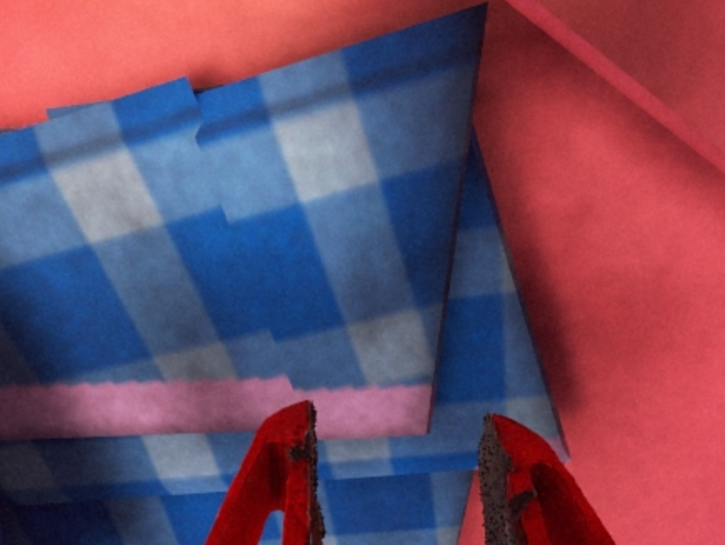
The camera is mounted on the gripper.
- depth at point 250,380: 12.3 cm.
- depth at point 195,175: 10.3 cm.
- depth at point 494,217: 11.1 cm.
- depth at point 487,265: 11.5 cm.
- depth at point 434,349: 11.9 cm.
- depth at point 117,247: 11.0 cm.
